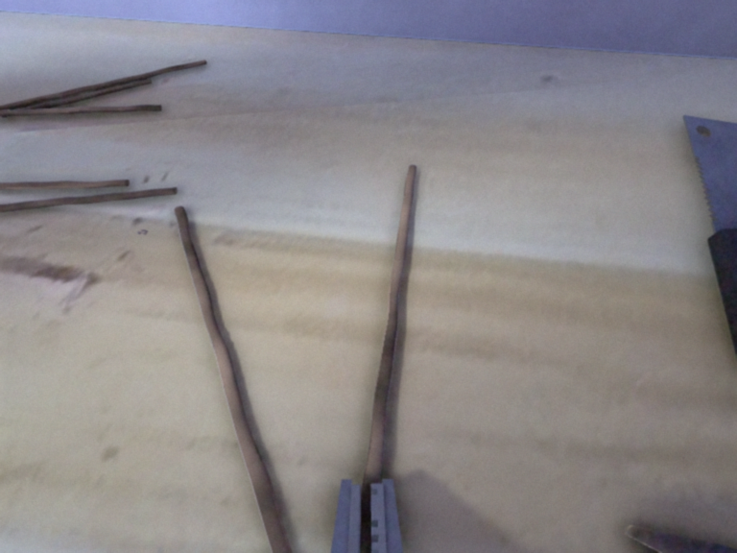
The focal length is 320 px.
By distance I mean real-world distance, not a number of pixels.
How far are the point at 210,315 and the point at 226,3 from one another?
36.3 centimetres

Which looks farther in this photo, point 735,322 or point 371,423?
point 735,322

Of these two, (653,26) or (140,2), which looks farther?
(140,2)

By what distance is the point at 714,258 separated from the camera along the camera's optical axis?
16.8 centimetres

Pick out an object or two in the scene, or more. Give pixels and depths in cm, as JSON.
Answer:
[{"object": "loose stick", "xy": [75, 91], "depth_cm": 25.9}, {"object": "long thin wooden stick", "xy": [254, 472], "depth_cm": 11.6}]

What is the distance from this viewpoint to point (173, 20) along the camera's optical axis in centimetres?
35.3

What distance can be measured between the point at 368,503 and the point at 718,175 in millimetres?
278

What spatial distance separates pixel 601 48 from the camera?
32.1 cm

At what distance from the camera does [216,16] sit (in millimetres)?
344

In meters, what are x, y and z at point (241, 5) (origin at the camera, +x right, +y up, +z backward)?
(-0.133, 0.284, -0.332)

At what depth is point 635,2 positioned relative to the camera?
0.289 m

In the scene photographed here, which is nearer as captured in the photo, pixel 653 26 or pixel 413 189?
pixel 413 189

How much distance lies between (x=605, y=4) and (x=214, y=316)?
16.63 inches

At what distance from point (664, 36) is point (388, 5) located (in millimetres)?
269

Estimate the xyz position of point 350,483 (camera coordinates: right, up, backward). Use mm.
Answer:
(-6, -70, -107)

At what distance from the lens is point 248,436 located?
4.82 inches

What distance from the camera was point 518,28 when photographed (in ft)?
1.038

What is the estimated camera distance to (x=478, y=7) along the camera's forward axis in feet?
1.007
